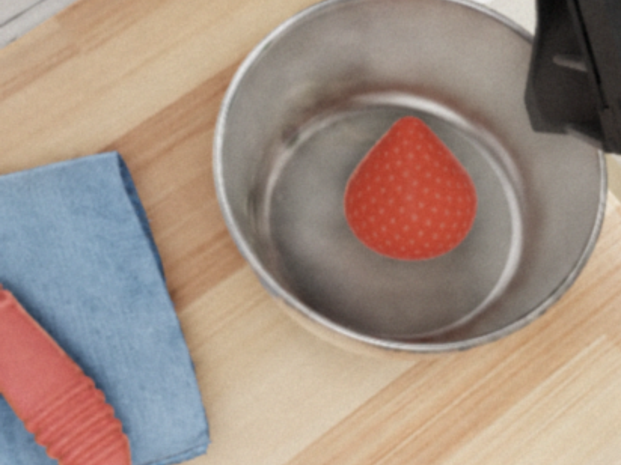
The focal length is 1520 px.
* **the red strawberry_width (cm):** 4.0
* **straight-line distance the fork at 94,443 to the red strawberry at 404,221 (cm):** 11.4
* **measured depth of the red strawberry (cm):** 46.0
